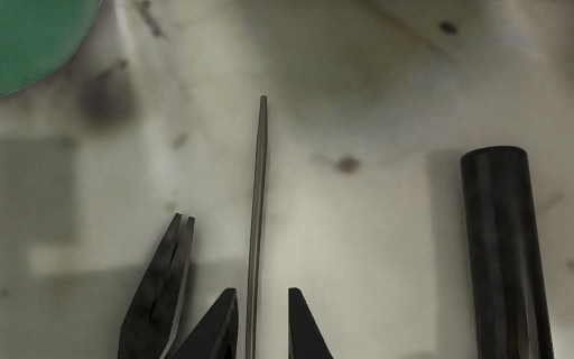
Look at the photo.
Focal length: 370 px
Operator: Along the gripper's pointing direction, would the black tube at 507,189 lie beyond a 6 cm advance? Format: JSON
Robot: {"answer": false}
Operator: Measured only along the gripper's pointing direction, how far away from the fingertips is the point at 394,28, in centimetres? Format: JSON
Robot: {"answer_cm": 9.6}
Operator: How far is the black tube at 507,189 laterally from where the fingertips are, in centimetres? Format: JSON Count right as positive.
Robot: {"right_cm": 8.2}
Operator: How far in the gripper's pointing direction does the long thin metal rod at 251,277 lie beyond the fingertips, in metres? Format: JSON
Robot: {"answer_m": 0.024}
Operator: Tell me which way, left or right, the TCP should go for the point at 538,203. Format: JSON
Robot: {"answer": "right"}
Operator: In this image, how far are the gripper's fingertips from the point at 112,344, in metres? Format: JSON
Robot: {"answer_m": 0.069}
